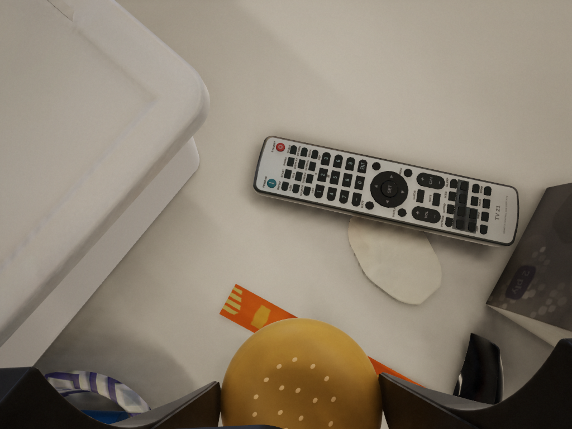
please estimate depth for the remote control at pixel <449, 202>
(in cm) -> 26.2 centimeters
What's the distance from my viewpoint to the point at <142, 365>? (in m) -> 0.275 meters
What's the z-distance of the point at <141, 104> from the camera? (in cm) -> 16.9 centimeters
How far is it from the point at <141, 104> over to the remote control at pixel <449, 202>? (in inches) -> 8.8 inches
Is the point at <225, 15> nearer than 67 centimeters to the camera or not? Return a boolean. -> true
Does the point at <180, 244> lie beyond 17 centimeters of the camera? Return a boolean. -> true
